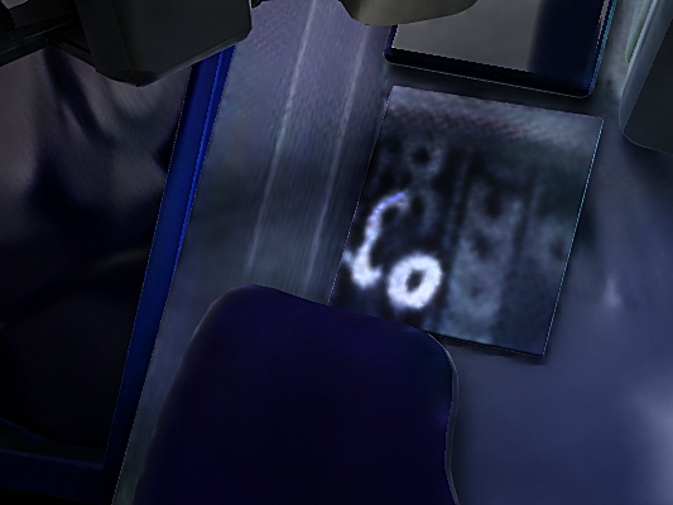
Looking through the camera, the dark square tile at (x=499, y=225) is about 298 mm away.
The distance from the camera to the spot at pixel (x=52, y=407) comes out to 550 mm.
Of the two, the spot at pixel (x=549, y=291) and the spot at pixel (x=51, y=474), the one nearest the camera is the spot at pixel (x=549, y=291).
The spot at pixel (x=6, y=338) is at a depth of 574 mm.
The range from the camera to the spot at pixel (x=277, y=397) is 266 mm.
